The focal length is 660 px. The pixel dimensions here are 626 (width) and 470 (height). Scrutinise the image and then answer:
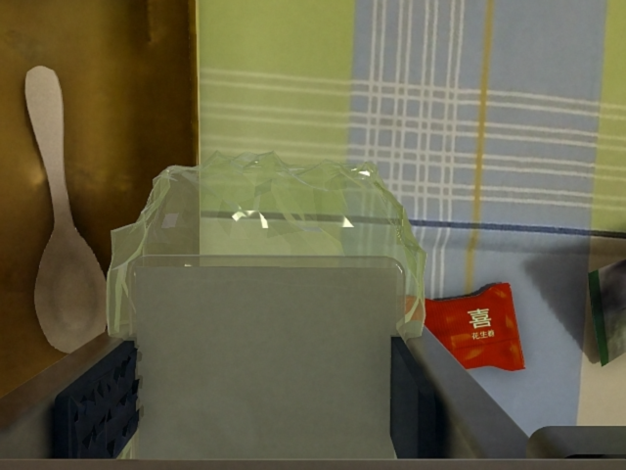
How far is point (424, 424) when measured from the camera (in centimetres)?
9.4

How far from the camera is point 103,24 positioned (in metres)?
0.33

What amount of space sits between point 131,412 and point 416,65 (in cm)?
28.1

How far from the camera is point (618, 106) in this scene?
0.38 m

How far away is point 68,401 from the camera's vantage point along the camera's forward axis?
9.5 centimetres

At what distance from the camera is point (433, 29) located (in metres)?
0.36

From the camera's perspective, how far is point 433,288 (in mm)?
365

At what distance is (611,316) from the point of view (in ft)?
1.13

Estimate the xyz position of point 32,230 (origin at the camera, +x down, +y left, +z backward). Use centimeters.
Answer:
(-0.2, 13.9, -32.6)

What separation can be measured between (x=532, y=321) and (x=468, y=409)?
306 mm

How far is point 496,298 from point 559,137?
0.326 feet

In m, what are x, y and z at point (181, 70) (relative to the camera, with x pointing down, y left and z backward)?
(-0.084, 0.067, -0.334)

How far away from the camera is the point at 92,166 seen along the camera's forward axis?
1.080 feet

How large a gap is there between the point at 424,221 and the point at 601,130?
11.8 cm

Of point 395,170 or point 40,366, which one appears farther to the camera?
point 395,170

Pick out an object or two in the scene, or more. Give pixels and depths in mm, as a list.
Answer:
- white spoon [68,268]: 327 mm

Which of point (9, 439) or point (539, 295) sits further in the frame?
point (539, 295)

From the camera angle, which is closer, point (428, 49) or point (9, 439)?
point (9, 439)
